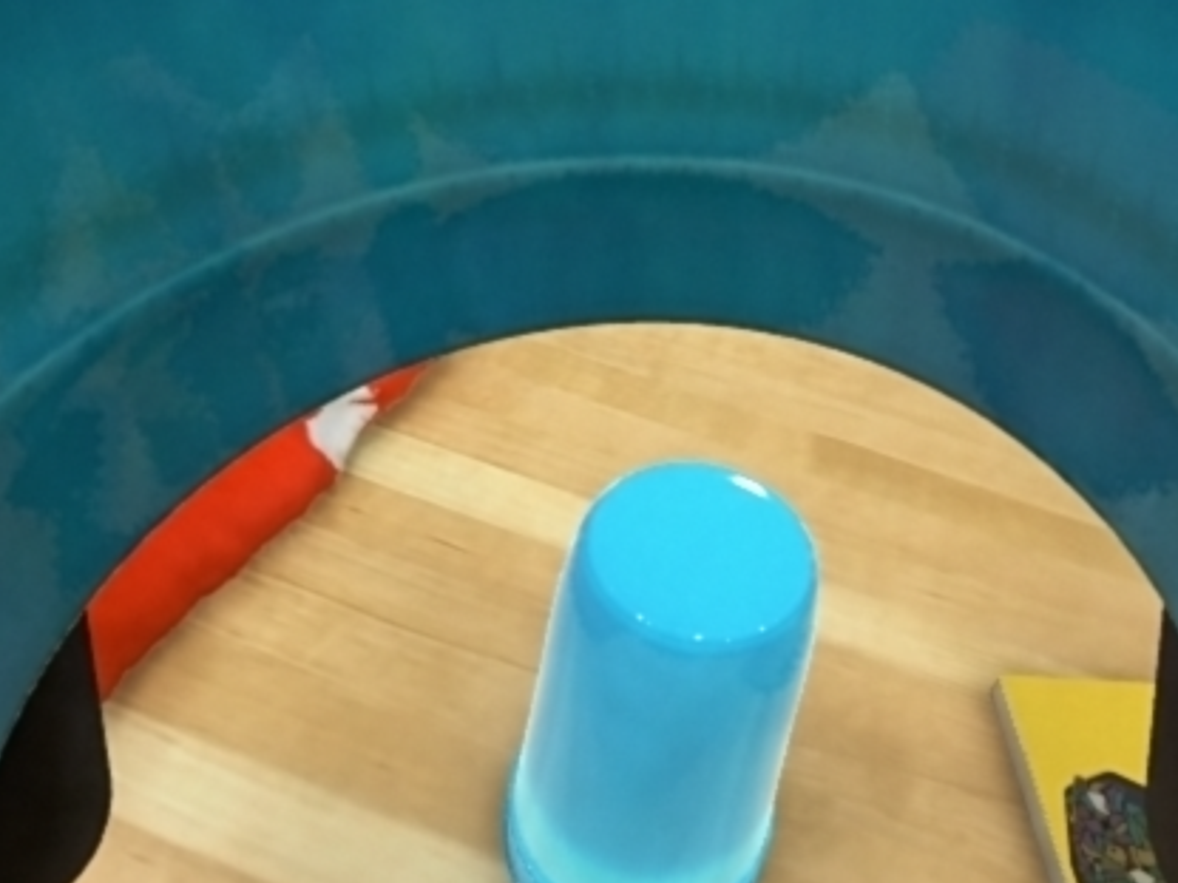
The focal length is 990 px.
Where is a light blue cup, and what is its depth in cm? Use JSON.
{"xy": [634, 850], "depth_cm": 22.5}
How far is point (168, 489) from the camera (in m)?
0.07
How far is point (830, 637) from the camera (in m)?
0.34
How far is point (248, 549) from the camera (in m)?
0.32
